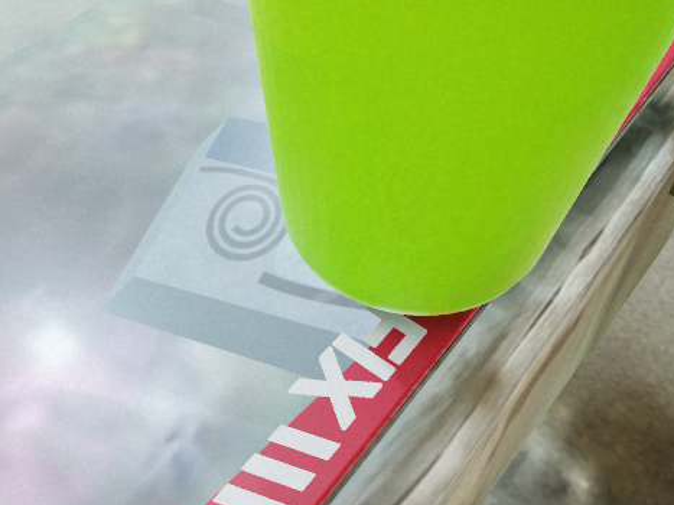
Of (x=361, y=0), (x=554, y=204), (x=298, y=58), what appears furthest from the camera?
(x=554, y=204)

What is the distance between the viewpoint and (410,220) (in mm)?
169

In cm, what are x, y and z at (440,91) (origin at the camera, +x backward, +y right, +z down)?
(-13.4, 2.1, -3.2)

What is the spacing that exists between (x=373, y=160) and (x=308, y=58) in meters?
0.028

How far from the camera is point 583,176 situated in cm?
17.5

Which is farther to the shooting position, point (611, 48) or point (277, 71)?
point (277, 71)

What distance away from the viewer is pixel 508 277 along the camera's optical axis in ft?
0.660

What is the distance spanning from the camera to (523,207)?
0.168 metres

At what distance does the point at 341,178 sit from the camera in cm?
16.6

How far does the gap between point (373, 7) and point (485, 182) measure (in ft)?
0.169

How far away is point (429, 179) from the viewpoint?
0.509 ft

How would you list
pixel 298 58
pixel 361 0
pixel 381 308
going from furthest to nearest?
pixel 381 308 → pixel 298 58 → pixel 361 0

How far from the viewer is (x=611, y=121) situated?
0.156 m

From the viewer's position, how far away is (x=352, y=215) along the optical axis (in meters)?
0.176

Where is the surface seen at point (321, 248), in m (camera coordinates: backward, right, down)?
(-0.199, -0.005, -0.001)

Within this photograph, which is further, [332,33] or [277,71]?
[277,71]

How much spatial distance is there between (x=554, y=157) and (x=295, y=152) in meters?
0.065

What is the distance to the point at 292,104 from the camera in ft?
0.527

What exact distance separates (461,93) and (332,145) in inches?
1.46

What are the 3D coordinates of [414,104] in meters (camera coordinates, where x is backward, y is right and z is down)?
(-0.138, 0.016, -0.031)

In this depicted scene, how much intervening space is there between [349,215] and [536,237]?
0.176 ft

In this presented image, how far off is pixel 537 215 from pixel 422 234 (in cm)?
3.1

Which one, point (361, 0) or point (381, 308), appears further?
point (381, 308)
